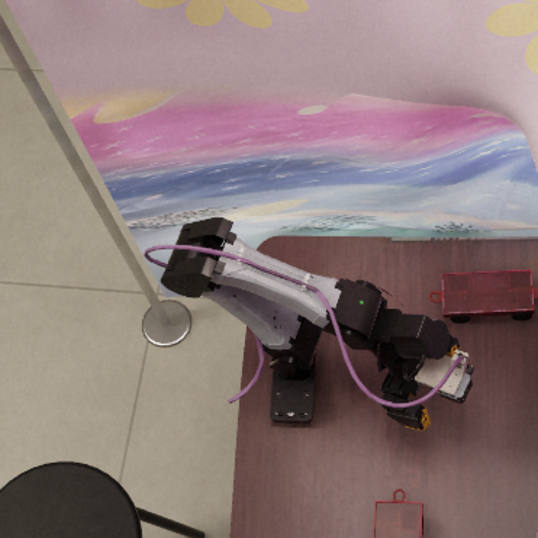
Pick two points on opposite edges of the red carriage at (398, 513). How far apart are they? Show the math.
Real size ≈ 7.5 cm
Edge pixels: (374, 513), (423, 513)
Size in the image = 423 − 374 = 49 px
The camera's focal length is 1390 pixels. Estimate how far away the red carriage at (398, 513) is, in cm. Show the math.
Distance from the camera = focal length × real size ÷ size in the image = 1390 × 7.5 ÷ 49 = 212.8 cm
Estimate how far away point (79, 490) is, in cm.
256.3
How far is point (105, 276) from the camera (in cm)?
329.7
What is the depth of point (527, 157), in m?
2.214
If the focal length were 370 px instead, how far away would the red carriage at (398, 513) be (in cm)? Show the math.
Distance from the camera = focal length × real size ÷ size in the image = 370 × 7.5 ÷ 49 = 56.6 cm
